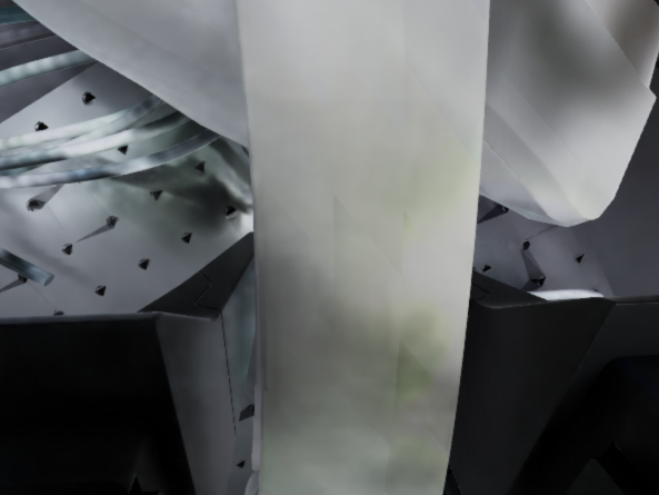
depth of pixel (158,255) (centimetres) ... 15
larger camera distance pixel (491,266) or pixel (172,226) ... pixel (491,266)
less depth (pixel (243,119) vs pixel (62,188)) ... pixel (243,119)
range to pixel (485,438) (centimetres) ... 7
camera range to pixel (600,179) (centimetres) ... 7
